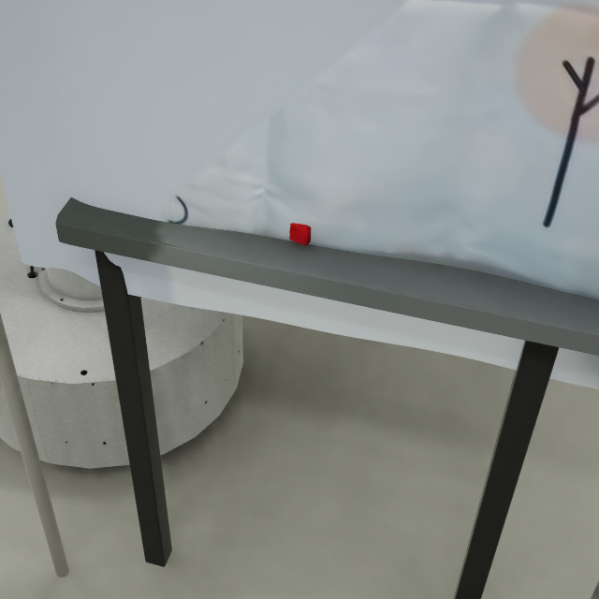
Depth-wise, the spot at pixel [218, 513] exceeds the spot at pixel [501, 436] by fifty-two centimetres.
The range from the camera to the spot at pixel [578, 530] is one hundred sixty-four centimetres.
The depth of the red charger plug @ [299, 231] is one hundred centimetres.
